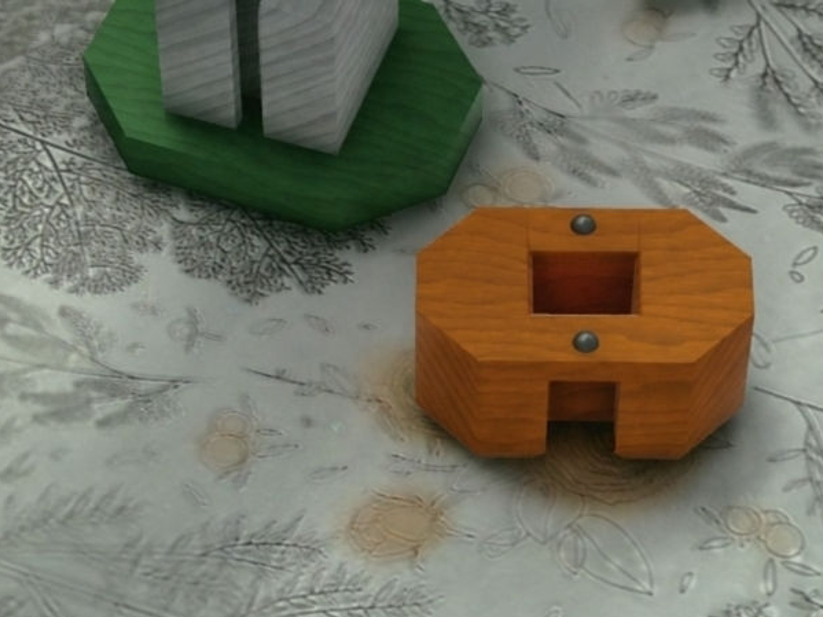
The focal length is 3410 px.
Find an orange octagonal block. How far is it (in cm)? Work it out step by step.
Pixel: (532, 345)
Endpoints: (415, 331), (752, 334)
Span in pixels = √((752 − 415)² + (334 − 331)²) = 337 px
Actual span ≈ 7.6 cm
Depth = focal length × actual span / span in pixels = 3410 × 7.6 / 337 = 76.9 cm
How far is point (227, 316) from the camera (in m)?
0.813
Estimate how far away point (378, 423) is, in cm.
79.3
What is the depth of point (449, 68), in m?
0.841
